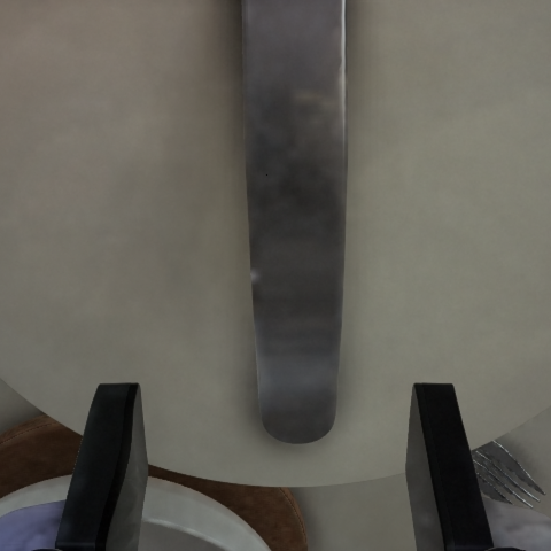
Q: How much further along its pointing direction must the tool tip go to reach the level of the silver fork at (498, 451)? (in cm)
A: 19.9 cm
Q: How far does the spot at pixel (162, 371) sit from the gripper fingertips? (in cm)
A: 9.9 cm
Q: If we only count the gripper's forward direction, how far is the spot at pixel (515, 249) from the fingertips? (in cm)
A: 7.7 cm
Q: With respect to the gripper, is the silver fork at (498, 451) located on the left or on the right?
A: right
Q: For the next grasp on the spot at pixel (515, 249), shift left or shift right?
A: right
